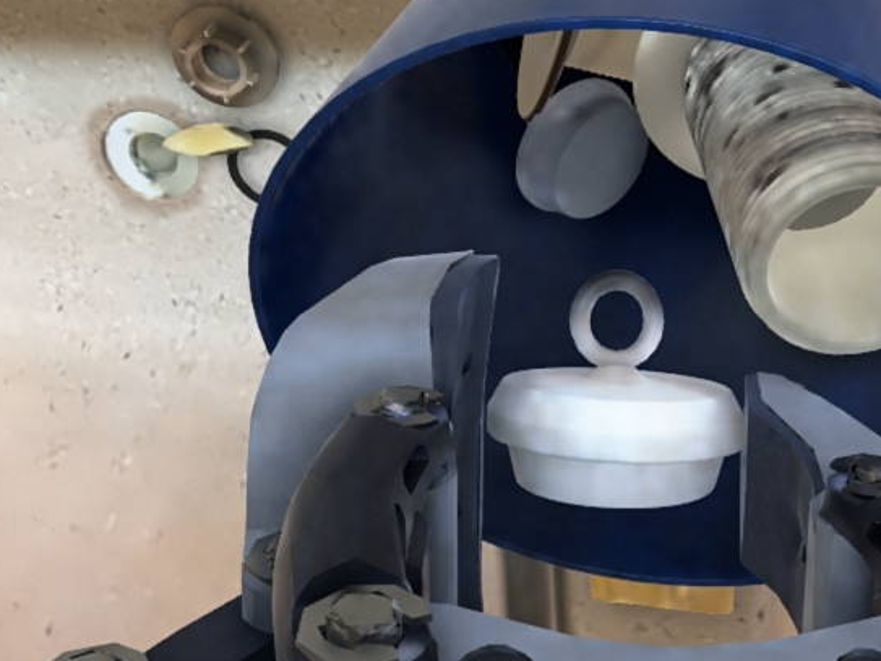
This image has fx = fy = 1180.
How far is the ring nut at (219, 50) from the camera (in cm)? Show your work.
Physical size ≈ 6.0 cm
Opposite edges: (183, 14), (265, 97)
Size in pixels = √((265 − 183)² + (97 − 14)²) = 117 px
Depth = focal length × physical size ÷ size in pixels = 1180 × 6.0 ÷ 117 = 60.5 cm
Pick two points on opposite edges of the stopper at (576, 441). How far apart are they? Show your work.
Physical size ≈ 2.6 cm
Opposite edges: (520, 485), (666, 373)
Size in pixels = √((666 − 520)² + (485 − 373)²) = 184 px
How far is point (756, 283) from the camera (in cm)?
19.2
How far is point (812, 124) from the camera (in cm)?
19.7
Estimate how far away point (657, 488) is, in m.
0.14
